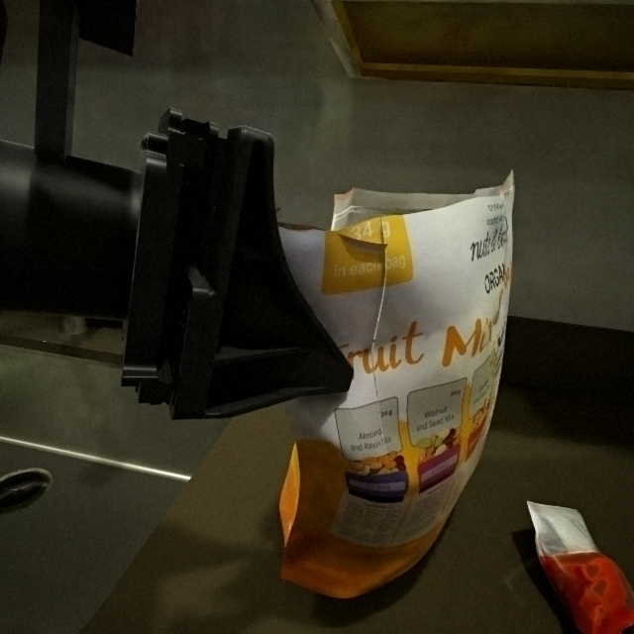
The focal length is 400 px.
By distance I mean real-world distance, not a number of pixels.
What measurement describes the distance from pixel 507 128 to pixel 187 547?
2.099 ft

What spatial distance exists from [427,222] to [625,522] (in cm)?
40.5

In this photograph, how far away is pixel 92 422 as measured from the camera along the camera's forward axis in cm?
71.0

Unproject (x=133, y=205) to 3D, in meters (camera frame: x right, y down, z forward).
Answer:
(-0.060, -0.036, 0.132)

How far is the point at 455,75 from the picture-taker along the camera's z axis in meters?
0.549

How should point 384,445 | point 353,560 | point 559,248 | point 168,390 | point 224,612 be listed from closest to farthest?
point 168,390 < point 384,445 < point 353,560 < point 224,612 < point 559,248

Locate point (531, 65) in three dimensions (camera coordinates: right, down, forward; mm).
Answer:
(277, -324, 519)

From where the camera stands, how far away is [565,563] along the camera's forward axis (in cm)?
30.6

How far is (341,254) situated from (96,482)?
703 millimetres

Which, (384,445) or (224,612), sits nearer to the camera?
(384,445)

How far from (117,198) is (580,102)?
0.642m

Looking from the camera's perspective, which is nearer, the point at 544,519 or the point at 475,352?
the point at 475,352

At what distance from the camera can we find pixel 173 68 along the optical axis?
633 millimetres

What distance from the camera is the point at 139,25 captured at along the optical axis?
623 mm

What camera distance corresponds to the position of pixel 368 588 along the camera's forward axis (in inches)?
10.56

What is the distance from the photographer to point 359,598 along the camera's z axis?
0.304m

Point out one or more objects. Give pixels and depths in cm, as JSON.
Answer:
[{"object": "big packet", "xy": [397, 486], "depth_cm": 21.7}]

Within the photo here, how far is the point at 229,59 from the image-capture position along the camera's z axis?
613 millimetres
